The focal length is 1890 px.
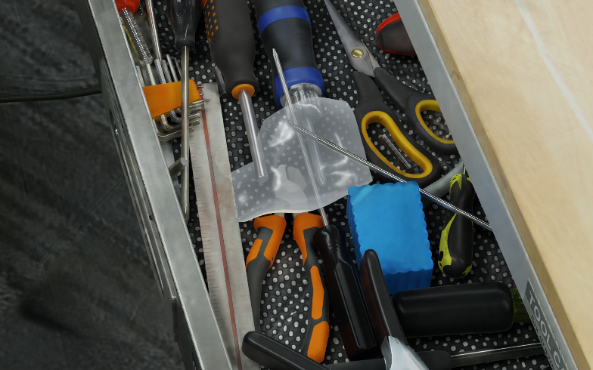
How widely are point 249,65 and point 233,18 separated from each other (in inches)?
1.47

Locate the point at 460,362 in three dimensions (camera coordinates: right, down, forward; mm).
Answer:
(100, 108, 1156)

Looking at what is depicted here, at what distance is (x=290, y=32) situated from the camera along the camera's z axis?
50.60 inches

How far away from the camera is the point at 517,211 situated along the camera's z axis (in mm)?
1096

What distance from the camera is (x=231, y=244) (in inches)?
47.27

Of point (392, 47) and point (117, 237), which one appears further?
point (117, 237)

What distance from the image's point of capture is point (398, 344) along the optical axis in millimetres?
1122

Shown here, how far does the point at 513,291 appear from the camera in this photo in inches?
46.17

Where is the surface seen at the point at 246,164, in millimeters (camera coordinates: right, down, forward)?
(-33, -14, 1259)

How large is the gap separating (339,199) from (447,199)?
0.071m

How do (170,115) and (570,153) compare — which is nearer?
(570,153)

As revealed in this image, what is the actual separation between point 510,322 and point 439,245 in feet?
0.273

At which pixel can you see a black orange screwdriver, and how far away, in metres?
(233,1), 1.304 metres

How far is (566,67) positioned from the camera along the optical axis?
3.787ft

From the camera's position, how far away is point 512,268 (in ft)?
3.697

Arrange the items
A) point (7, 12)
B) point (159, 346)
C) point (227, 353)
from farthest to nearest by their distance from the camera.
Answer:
point (7, 12)
point (159, 346)
point (227, 353)

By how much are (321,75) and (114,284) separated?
0.849 metres

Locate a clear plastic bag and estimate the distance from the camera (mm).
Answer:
(290, 148), 1231 mm

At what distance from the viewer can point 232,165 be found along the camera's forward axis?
1.258 m
